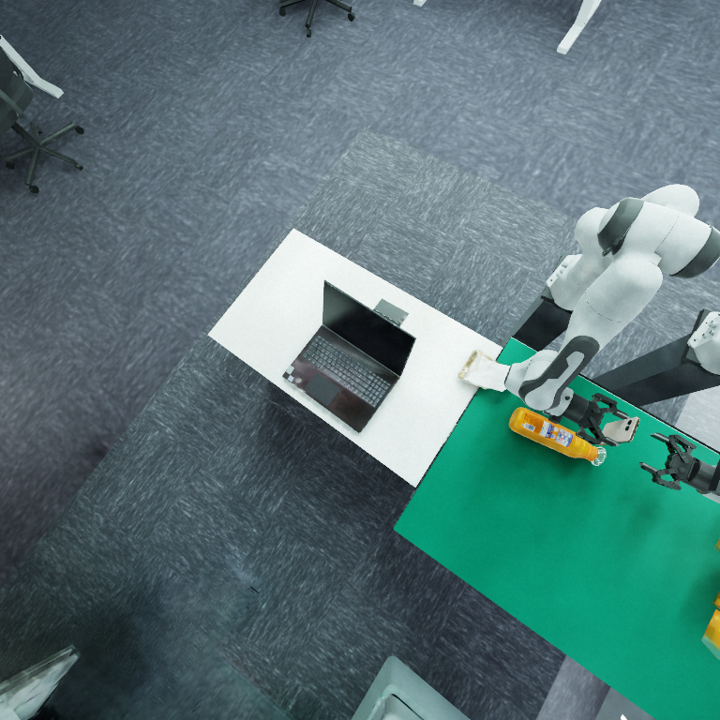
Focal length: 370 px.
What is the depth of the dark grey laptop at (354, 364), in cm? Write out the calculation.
True span ≈ 37.0 cm
Opposite edges: (312, 337), (392, 388)
Span in pixels = √((392 − 312)² + (388 − 337)²) = 95 px
Distance from the camera = focal length × true span ÷ span in pixels = 370 × 37.0 ÷ 95 = 144.1 cm
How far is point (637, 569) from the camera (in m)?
1.150
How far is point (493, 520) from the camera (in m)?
1.226
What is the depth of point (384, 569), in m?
1.888
